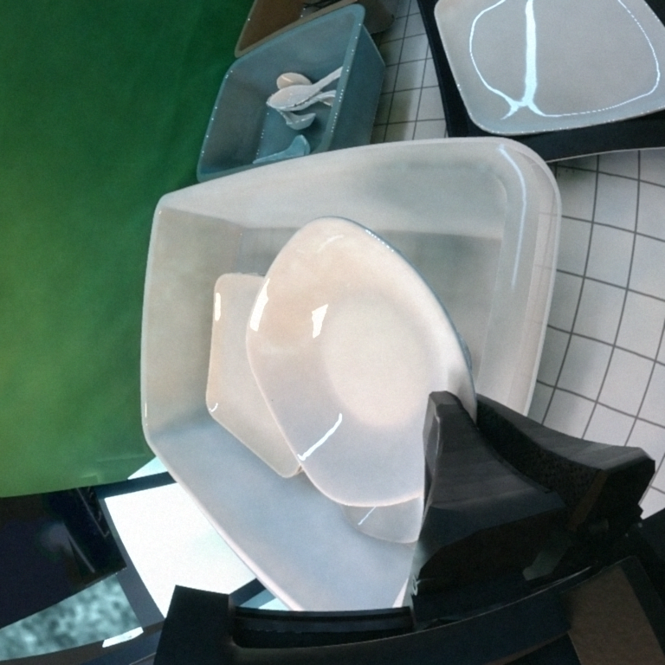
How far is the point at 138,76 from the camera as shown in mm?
378

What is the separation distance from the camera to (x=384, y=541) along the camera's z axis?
34.0 centimetres

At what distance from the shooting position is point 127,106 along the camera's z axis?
1.277 feet

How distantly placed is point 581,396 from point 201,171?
22.50 inches

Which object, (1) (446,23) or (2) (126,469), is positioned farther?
(2) (126,469)

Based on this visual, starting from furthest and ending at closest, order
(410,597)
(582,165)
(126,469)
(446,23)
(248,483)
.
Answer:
(126,469), (248,483), (446,23), (582,165), (410,597)

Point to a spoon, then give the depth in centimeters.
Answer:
(292, 92), 43.2 centimeters

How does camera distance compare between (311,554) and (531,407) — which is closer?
(531,407)

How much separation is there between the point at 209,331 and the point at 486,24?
586 millimetres

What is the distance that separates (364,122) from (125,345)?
0.503m

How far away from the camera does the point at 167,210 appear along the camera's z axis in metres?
0.449

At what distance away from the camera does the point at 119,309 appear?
49.2cm

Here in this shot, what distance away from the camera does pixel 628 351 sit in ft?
0.671

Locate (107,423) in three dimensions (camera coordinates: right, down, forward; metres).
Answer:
(-0.409, 0.166, 0.518)

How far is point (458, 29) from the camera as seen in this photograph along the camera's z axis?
0.861ft

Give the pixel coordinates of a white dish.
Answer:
(362, 383)

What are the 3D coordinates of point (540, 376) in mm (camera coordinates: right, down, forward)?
(180, 38, 257)

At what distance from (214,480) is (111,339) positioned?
0.293 meters

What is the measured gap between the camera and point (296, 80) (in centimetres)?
43.6
